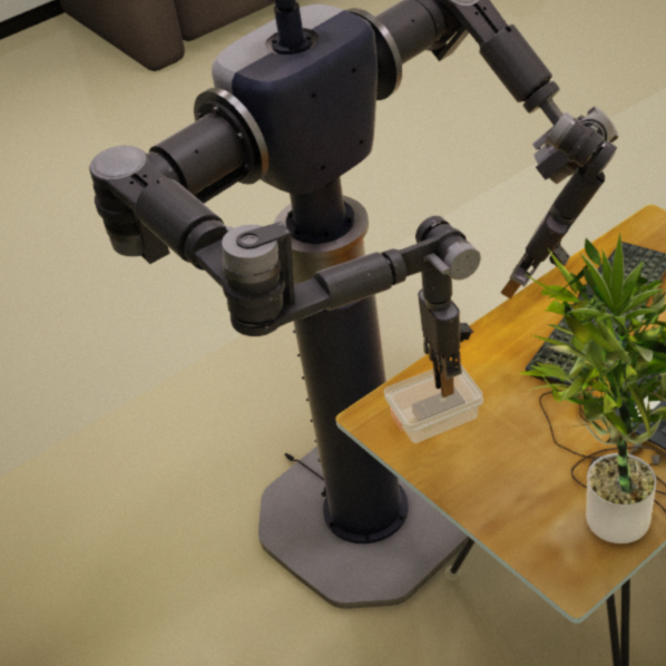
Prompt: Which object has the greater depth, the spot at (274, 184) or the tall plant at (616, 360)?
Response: I'd go with the spot at (274, 184).

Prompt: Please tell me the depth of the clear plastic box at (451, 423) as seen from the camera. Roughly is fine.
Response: 7 feet from the camera.

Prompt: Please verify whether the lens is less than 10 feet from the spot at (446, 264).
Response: Yes.

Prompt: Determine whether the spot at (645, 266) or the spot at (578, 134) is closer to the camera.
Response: The spot at (578, 134).

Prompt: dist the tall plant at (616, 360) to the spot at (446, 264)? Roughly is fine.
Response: About 1 foot.

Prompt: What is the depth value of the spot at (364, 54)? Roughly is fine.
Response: Depth: 6 feet.

